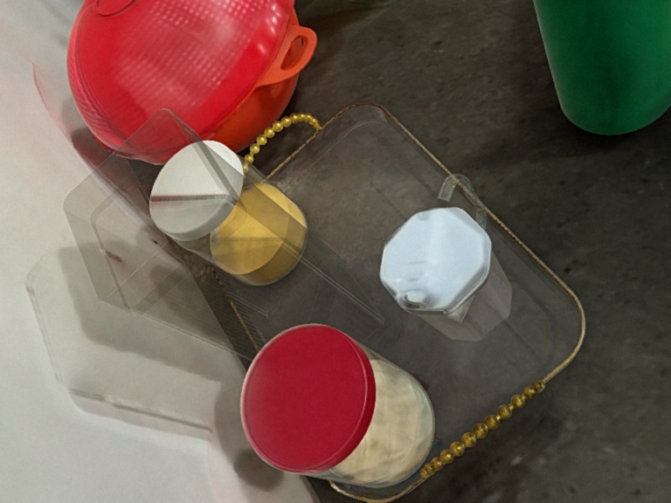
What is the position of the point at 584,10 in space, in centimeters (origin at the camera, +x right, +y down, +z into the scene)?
(16.4, -15.8, 40.8)

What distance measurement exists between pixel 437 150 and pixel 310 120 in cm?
13.6

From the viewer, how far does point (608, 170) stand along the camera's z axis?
21.23 inches

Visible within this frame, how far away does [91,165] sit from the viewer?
29.25 inches

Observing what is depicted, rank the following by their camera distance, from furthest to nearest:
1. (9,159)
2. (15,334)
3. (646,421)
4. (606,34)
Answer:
(9,159), (646,421), (606,34), (15,334)

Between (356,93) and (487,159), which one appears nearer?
(487,159)

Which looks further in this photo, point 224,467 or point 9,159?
point 9,159

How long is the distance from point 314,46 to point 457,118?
0.525 ft

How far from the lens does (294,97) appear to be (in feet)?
2.48

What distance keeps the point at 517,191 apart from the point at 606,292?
12.4cm

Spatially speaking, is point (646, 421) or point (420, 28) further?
point (420, 28)

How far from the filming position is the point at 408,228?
478 millimetres

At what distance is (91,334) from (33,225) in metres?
0.12

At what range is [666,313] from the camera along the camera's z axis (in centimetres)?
47.5

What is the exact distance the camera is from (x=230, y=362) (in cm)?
63.8

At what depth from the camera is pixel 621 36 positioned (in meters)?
0.42

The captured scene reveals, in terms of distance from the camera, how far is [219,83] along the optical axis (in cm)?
60.7

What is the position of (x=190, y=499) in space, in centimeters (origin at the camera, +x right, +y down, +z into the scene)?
(-9.5, 16.2, 40.7)

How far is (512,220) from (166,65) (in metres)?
0.36

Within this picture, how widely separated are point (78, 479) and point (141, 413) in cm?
9.9

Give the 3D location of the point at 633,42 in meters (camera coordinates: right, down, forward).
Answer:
(0.206, -0.144, 0.429)

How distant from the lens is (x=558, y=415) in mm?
482

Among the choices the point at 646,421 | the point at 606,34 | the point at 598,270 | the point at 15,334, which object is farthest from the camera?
the point at 598,270
